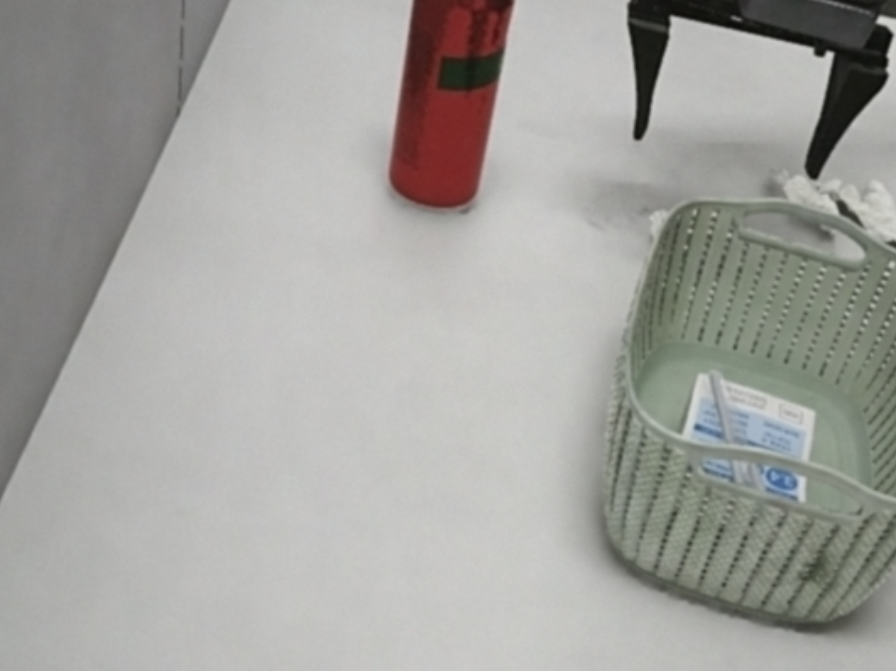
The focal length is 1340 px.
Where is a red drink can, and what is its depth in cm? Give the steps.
Location: (423, 164)
Endpoints: (402, 73), (498, 87)
Span in the image = sqrt((498 - 402)**2 + (87 - 73)**2) = 97 px
Physical span ~ 5.5 cm
Depth = focal length * physical span / span in the image = 1340 * 5.5 / 97 = 76.0 cm
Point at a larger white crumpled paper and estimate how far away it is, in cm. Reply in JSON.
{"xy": [876, 212], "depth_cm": 90.0}
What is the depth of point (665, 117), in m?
0.981
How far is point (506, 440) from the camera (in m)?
0.668
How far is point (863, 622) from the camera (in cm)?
62.3
